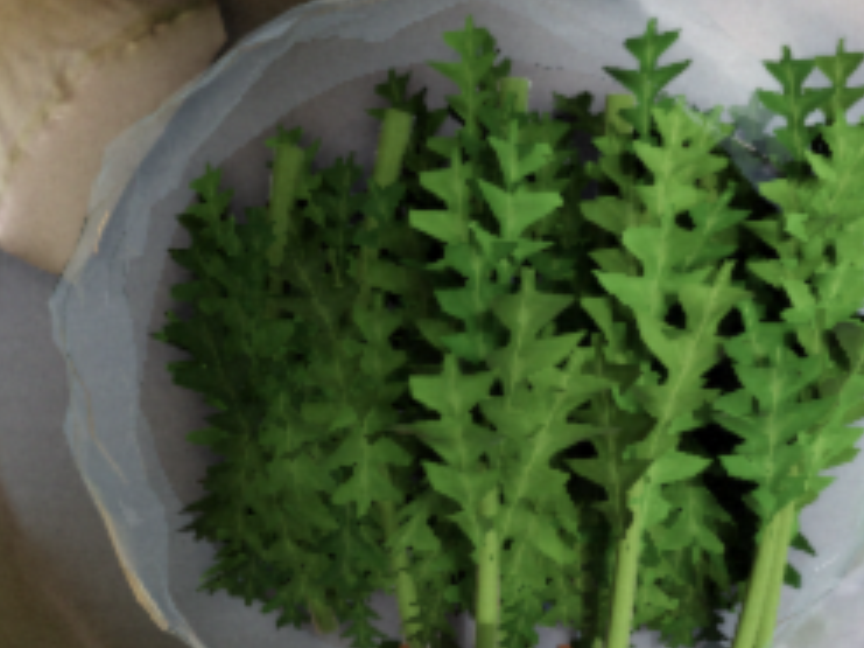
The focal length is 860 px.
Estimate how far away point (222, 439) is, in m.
0.259
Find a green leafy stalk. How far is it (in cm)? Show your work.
Location: (480, 257)
Endpoints: (417, 372), (604, 392)
Apparent span = sqrt((604 - 417)**2 + (392 - 372)**2) = 188 px
Actual span ~ 5.1 cm
Depth = focal length * actual span / apparent span = 860 * 5.1 / 188 = 23.3 cm
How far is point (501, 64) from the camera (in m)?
0.235
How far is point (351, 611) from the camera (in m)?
0.271
